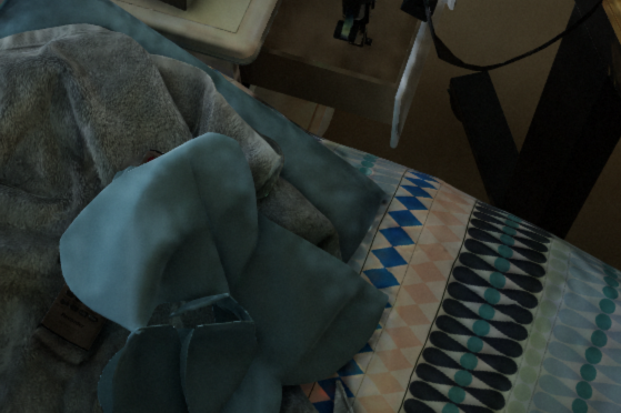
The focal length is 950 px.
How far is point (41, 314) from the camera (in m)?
0.885
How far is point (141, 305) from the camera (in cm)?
76.7
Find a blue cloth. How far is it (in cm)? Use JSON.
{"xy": [140, 235], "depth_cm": 78.6}
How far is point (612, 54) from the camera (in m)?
1.047
